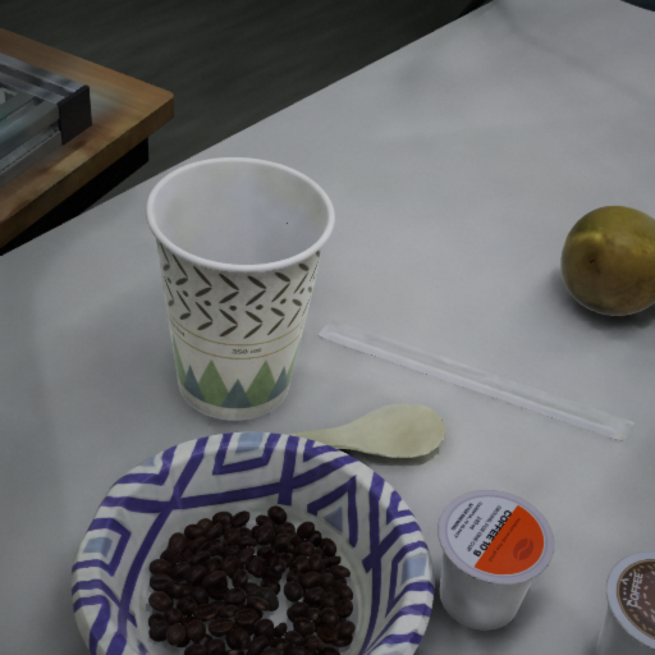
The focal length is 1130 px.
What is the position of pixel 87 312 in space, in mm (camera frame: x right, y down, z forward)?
(-136, -8, 639)

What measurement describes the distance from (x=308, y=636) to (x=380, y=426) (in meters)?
0.137

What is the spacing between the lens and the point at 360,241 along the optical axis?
711mm

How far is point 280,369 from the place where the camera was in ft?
1.865

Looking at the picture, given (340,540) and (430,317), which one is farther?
(430,317)

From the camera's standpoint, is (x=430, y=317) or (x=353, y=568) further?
(x=430, y=317)

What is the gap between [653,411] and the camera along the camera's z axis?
0.617 metres

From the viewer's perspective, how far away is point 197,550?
51.0cm

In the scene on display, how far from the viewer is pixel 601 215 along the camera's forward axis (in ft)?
2.125

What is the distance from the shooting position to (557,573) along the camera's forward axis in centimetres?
52.9

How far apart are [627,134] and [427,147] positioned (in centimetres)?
15.6

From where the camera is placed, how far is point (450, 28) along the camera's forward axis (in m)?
0.940

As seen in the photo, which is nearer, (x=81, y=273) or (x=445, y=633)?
(x=445, y=633)

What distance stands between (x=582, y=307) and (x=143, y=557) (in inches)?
12.38

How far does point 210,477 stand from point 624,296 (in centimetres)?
26.6

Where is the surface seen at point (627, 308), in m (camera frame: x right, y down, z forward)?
(0.173, -0.011, 0.649)

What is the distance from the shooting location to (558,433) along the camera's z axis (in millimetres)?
599
